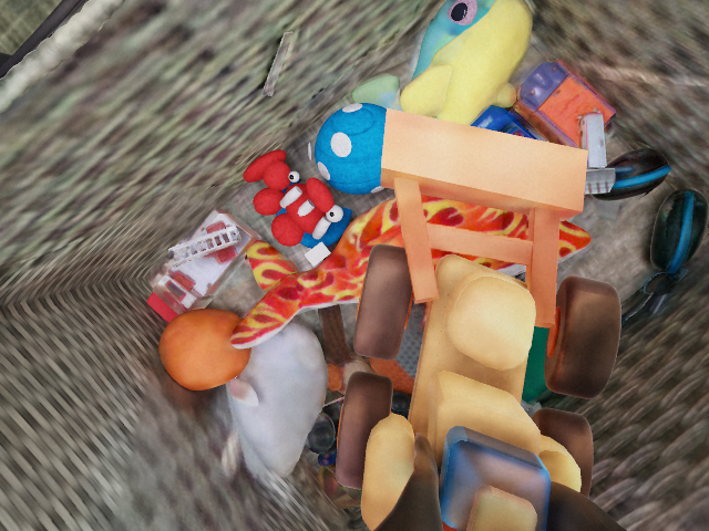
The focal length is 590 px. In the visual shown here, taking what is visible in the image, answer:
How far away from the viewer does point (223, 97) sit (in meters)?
0.385

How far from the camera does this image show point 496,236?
166 mm

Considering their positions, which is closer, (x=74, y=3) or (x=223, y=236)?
(x=74, y=3)

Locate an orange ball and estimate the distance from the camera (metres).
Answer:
[207,365], 0.505 metres

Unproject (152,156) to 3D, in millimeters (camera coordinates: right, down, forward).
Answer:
(-131, -71, 383)

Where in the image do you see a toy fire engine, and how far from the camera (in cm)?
(234, 238), 53.6 cm

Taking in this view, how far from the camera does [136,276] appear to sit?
57.8 centimetres

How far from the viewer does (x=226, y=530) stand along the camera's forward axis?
42.4cm

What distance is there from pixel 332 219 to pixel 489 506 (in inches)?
15.48

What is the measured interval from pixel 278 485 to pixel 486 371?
1.304 ft

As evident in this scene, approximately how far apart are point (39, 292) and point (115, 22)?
0.262 metres

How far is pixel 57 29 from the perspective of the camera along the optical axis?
0.230 metres

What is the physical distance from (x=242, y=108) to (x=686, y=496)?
37.1 centimetres

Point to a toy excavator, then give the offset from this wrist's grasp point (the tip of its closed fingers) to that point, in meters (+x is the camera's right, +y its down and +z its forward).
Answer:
(472, 429), offset (-0.004, -0.016, -0.014)

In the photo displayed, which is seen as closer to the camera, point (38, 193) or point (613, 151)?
point (38, 193)

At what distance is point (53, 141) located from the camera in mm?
289

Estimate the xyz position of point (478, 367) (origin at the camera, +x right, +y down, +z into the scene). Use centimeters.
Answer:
(3.5, 2.9, 16.8)

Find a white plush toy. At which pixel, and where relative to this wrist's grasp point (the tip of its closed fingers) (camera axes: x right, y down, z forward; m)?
(297, 362), offset (-0.081, 0.030, 0.363)

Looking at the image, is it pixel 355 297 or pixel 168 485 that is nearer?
pixel 168 485

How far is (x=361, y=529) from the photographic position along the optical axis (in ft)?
1.800

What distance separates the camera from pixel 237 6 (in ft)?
1.009
